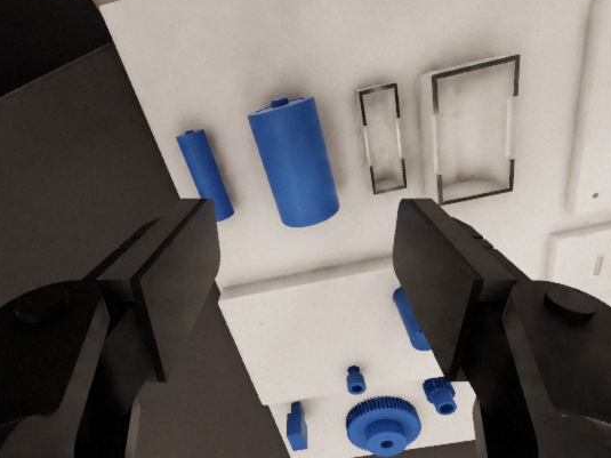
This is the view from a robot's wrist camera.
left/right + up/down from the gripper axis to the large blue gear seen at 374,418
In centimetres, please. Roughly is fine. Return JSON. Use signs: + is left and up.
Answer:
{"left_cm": -6, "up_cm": -22}
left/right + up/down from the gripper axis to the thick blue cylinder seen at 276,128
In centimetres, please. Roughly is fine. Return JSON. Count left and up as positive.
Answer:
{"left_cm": 1, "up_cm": 2}
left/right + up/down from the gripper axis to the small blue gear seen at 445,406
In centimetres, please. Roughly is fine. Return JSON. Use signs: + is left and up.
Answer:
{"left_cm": -11, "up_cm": -20}
